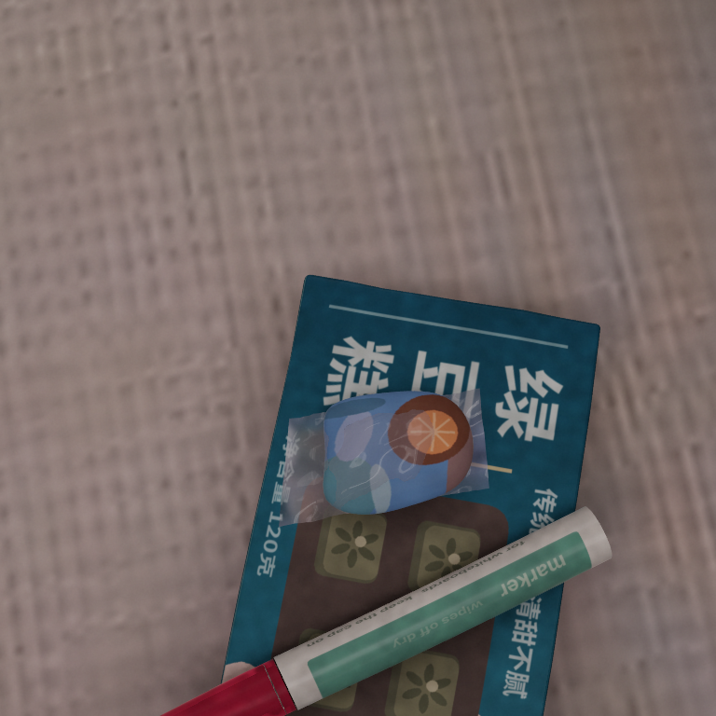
Prompt: Could you check if the spot at (557, 424) is closer to the camera than 70 centimeters? Write 1 for yes and 0 for no.
Response: 1

Prompt: For the log: distance between the spot at (290, 377) and the small blue packet located at (407, 447)? Tell me briefly.
Response: It comes to 4.6 centimeters.

Prompt: Tell me the distance from the viewpoint to the small blue packet located at (407, 447). Tell me briefly.
Response: Looks like 43.8 centimeters.

Prompt: From the camera, how far is the spot at (323, 520)? Tell me briefly.
Response: Somewhere near 44.5 centimeters.

Prompt: Can you tell how far the spot at (244, 676) is from the camera? Tell me briefly.
Response: Around 42.3 centimeters.

Prompt: Give the depth of the spot at (261, 548) relative to the camera. Tell me briefly.
Response: It's 44.3 centimeters away.

Prompt: If I'm looking through this camera, how far away is the spot at (277, 684)? Tell me briefly.
Response: About 41.9 centimeters from the camera.

Prompt: The spot at (523, 666) is how far from the camera? Tell me briefly.
Response: The spot at (523, 666) sits about 43.3 centimeters away.

